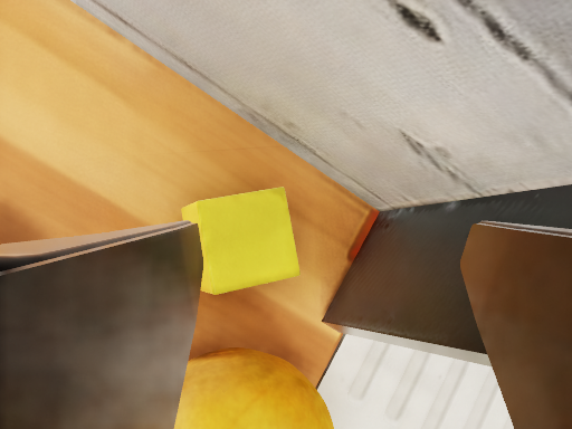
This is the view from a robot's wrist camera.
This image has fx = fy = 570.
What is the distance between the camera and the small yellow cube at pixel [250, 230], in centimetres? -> 18.2 centimetres
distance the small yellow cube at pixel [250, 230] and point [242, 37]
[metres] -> 0.059 metres
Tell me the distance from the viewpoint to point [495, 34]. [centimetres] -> 10.8 centimetres
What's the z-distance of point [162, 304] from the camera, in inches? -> 3.1 inches
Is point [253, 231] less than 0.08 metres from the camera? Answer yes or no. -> No
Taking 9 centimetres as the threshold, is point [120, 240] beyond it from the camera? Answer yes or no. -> No
